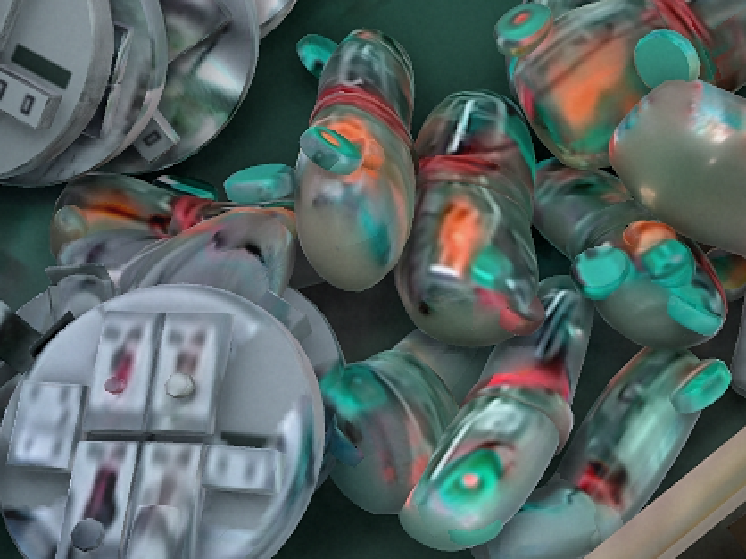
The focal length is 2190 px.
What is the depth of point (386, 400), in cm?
77.8
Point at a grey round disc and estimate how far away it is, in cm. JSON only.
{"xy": [181, 383], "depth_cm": 73.5}
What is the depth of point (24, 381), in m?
0.76
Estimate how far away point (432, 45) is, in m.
0.93
